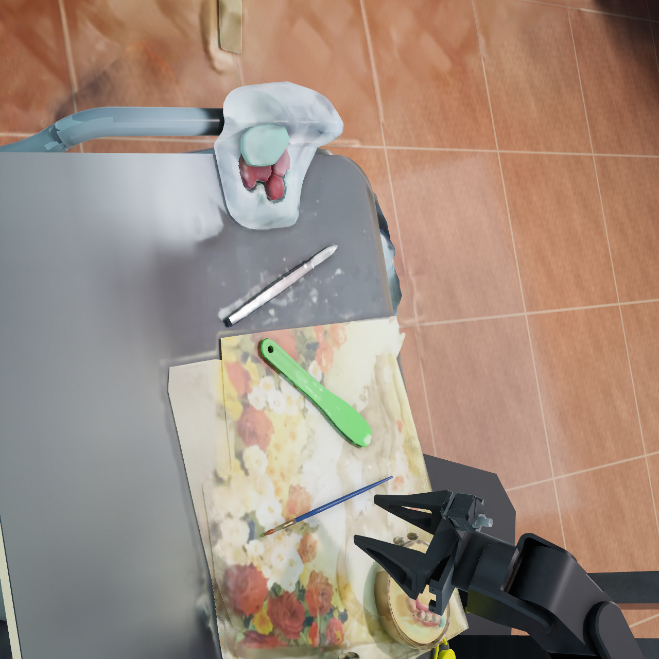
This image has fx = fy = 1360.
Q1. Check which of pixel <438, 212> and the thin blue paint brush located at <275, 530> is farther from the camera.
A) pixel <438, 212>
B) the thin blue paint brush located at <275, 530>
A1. A

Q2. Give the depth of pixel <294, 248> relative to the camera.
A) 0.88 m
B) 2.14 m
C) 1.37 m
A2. C

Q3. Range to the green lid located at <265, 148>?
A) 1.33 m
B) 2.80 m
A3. A

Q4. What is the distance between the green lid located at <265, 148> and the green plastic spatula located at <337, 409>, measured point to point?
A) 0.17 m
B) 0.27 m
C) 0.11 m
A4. B

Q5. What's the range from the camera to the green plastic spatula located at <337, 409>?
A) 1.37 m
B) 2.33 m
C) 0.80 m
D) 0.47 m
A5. A

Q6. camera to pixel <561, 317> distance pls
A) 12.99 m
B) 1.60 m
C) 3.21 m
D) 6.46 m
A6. C

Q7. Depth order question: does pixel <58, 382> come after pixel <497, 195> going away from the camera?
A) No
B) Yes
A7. A

